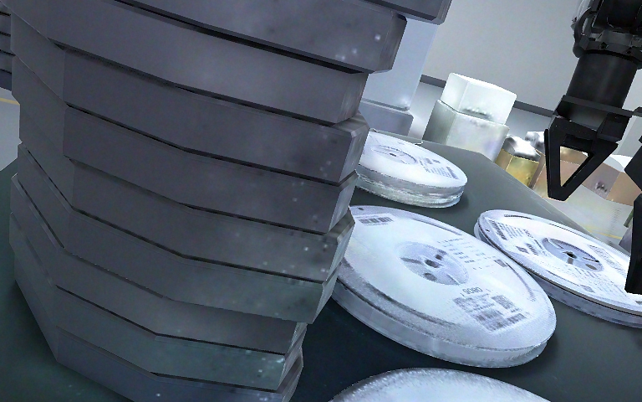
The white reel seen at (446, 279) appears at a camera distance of 32.4 centimeters.
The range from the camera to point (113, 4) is 13.3 centimeters.
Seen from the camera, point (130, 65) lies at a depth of 13.7 centimeters.
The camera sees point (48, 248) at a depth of 18.1 centimeters.
